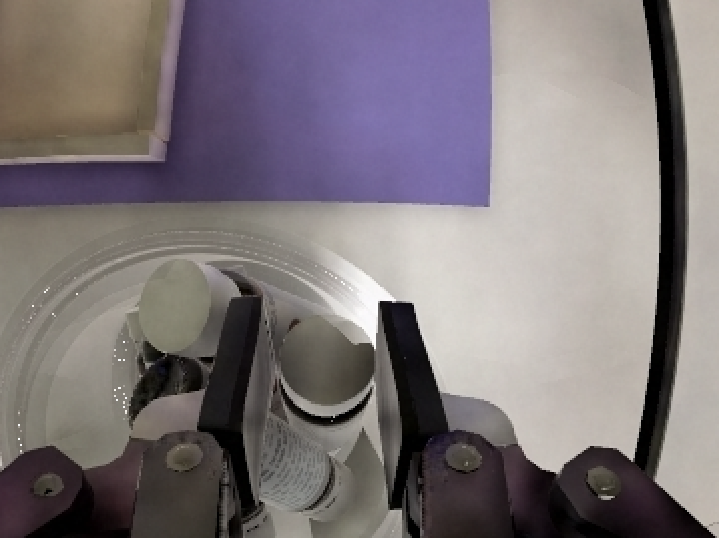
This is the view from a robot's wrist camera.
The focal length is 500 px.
Question: In this picture, how far from the camera is pixel 404,436?
Answer: Its depth is about 6.9cm.

Question: Please verify whether the lens is less than 21cm from pixel 149,306. (Y/N)
Answer: Y

Question: From this vantage point, how far off is pixel 338,199?
Answer: It's roughly 17.5cm from the lens.

